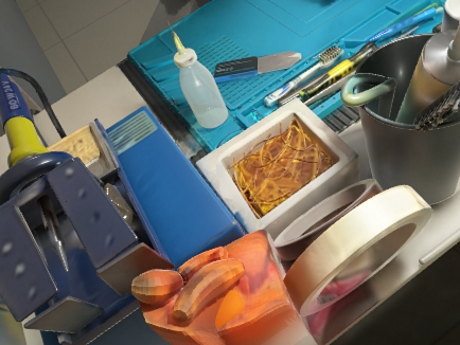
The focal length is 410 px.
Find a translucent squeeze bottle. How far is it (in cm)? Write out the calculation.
Pixel: (212, 114)
Opposite edges: (188, 102), (217, 87)
Apparent span = sqrt((217 - 188)^2 + (102 - 87)^2) = 33 px
Physical span: about 3.5 cm
Depth = focal length * physical span / apparent span = 410 * 3.5 / 33 = 43.5 cm
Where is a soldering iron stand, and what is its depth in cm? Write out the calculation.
Pixel: (89, 301)
Opposite edges: (17, 163), (125, 317)
Apparent span = sqrt((125 - 17)^2 + (317 - 163)^2) = 188 px
Physical span: about 10.7 cm
Depth = focal length * physical span / apparent span = 410 * 10.7 / 188 = 23.3 cm
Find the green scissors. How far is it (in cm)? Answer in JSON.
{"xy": [385, 87], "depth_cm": 29.5}
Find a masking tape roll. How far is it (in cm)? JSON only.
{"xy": [369, 232], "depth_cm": 23.4}
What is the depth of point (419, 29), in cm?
47.9
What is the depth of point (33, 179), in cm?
24.2
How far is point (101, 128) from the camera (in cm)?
32.9
